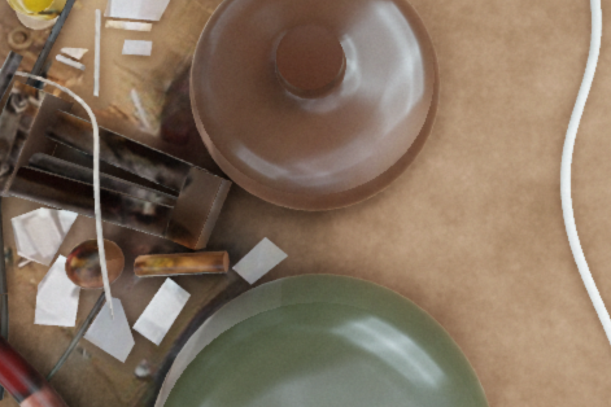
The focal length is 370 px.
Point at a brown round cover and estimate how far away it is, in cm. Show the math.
Position in the image: (297, 105)
Edges: (203, 141), (426, 29)
Size in the image = √((426 - 203)² + (141 - 29)²) = 250 px
True size ≈ 12.7 cm
Depth = focal length × true size / size in the image = 370 × 12.7 / 250 = 18.8 cm
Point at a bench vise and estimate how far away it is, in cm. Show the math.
Position in the image: (33, 143)
Edges: (10, 196), (73, 103)
Size in the image = √((73 - 10)² + (196 - 103)²) = 112 px
True size ≈ 6.1 cm
Depth = focal length × true size / size in the image = 370 × 6.1 / 112 = 20.2 cm
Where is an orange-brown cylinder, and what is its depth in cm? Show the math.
Position in the image: (171, 262)
Edges: (133, 266), (229, 261)
Size in the image = √((229 - 133)² + (266 - 261)²) = 96 px
True size ≈ 5.1 cm
Depth = focal length × true size / size in the image = 370 × 5.1 / 96 = 19.7 cm
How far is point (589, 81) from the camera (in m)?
0.209
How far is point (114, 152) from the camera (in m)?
0.205
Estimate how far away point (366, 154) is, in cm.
18.1
